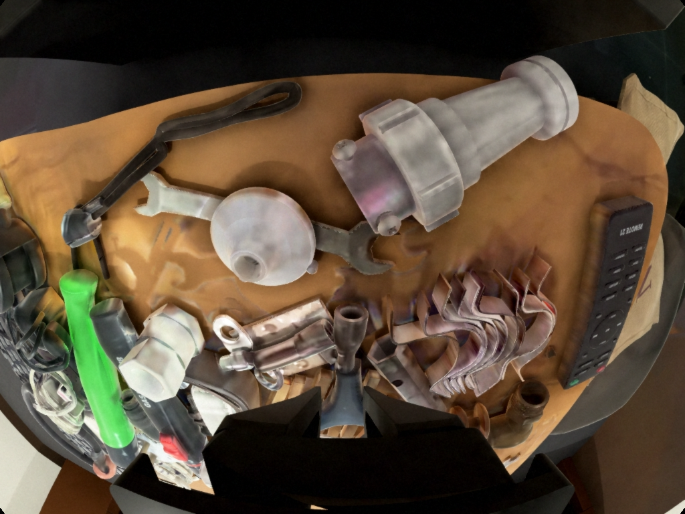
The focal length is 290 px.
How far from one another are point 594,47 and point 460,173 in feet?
1.57

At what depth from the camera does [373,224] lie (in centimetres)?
8.2

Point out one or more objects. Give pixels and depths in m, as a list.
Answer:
- dark remote control (593, 346): 0.132 m
- white charger cable (62, 402): 0.129 m
- plastic pipe fitting (395, 161): 0.074 m
- white round plastic disc (267, 249): 0.100 m
- metal bolt latch (263, 347): 0.143 m

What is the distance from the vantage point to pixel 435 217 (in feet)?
0.27

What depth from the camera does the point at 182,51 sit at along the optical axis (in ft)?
0.87

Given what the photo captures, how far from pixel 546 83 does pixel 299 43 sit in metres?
0.30

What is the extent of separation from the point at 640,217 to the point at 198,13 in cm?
33.6

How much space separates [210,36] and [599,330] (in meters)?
0.41

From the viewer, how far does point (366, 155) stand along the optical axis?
0.250 feet

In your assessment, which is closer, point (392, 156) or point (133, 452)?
point (392, 156)

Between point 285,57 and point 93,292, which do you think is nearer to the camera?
point 93,292

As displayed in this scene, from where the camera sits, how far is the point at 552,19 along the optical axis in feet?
0.40

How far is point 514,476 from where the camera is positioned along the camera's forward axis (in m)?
0.80

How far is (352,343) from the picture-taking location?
0.401ft

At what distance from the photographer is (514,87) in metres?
0.07

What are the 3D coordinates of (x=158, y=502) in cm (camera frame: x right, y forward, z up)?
(-3.5, 3.4, -4.7)

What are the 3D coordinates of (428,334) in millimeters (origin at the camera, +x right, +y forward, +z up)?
(38, 123, -34)

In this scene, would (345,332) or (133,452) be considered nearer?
(345,332)
